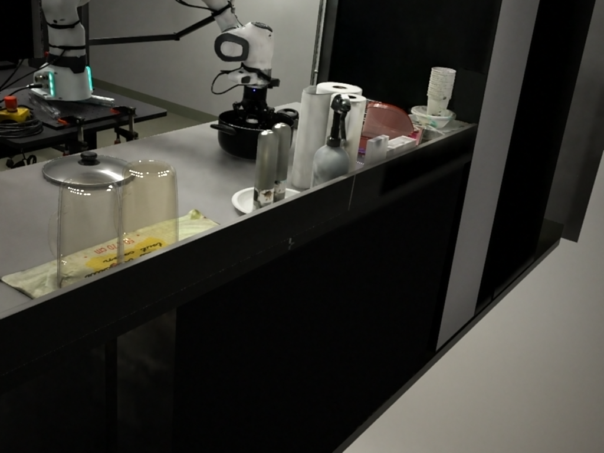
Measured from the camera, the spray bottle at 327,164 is 1.86 metres away.
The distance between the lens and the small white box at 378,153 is 2.00 metres.
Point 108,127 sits 2.28 metres from the camera.
